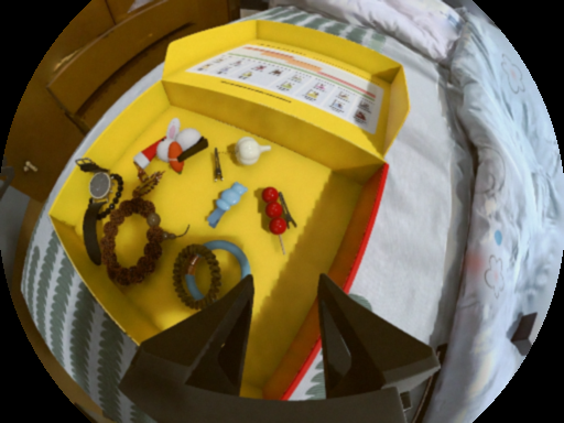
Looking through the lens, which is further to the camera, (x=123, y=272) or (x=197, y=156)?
(x=197, y=156)

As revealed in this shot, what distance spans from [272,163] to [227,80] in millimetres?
133

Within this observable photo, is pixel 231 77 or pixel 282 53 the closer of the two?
pixel 231 77

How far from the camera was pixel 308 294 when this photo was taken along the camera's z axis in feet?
0.583

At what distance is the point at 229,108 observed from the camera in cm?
21.9

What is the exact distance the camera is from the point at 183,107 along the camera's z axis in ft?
0.840

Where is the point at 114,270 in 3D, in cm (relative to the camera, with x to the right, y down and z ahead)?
(-17.9, 6.3, 14.8)

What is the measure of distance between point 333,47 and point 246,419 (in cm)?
47.8

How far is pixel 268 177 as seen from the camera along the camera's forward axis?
22.1 centimetres

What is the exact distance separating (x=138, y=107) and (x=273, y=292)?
30.9 centimetres

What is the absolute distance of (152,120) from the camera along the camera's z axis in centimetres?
24.5

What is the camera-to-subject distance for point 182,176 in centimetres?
21.4

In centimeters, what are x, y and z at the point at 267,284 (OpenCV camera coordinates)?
(-1.4, 7.0, 17.8)

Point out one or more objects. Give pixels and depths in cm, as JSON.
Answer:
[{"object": "blue hair clip", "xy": [226, 196], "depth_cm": 19.5}, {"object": "garlic hair clip", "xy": [248, 145], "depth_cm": 19.9}, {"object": "light blue bangle", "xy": [219, 245], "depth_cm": 18.0}, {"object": "brown beaded bracelet", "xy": [129, 274], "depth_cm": 14.7}, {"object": "black strap wristwatch", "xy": [101, 184], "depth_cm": 18.3}, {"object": "red candied fruit hair clip", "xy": [272, 197], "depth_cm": 19.5}]

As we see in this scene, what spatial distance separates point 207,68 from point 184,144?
0.146 m

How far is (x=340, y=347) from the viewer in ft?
0.249

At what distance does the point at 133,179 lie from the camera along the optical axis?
0.684 feet

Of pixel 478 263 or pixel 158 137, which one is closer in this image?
pixel 478 263
